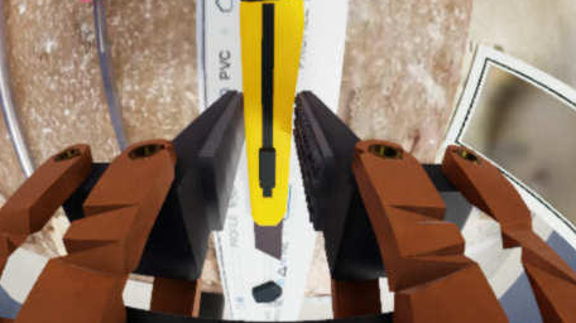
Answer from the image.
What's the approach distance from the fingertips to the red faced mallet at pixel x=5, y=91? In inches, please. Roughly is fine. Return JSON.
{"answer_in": 2}
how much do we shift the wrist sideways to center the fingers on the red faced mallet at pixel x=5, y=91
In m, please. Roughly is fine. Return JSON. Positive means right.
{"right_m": -0.24}
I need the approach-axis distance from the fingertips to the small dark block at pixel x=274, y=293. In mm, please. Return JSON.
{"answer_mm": 21}
